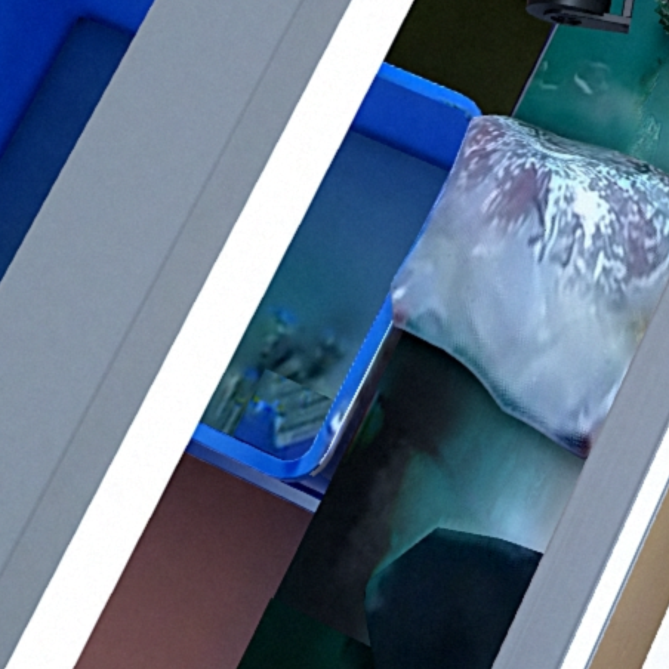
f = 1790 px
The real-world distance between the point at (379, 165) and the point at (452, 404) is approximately 44 centimetres.
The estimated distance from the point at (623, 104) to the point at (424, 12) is 56 centimetres.
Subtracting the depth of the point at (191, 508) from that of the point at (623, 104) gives -78 centimetres.
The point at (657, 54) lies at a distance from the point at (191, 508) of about 107 centimetres.
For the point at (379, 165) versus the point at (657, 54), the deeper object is the point at (379, 165).
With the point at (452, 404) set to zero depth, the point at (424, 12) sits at 54 centimetres.
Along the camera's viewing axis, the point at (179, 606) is 252 centimetres out.
